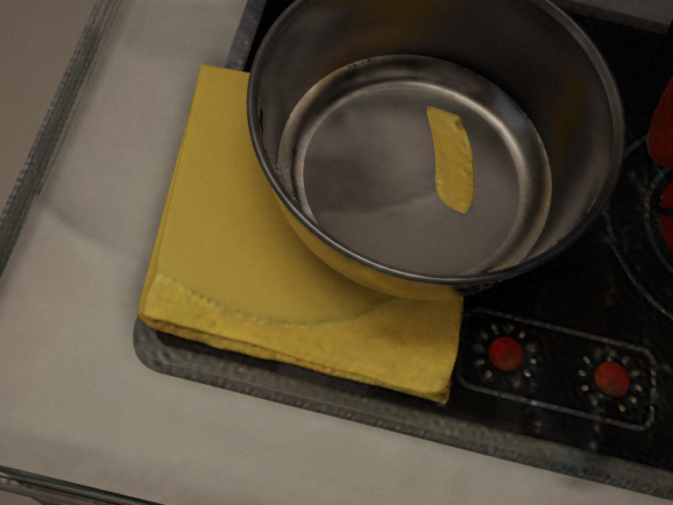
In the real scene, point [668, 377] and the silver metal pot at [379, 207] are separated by 113 mm, point to point.
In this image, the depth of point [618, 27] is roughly 347 mm.
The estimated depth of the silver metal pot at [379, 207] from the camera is 294 mm.
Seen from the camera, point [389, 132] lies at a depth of 307 mm.
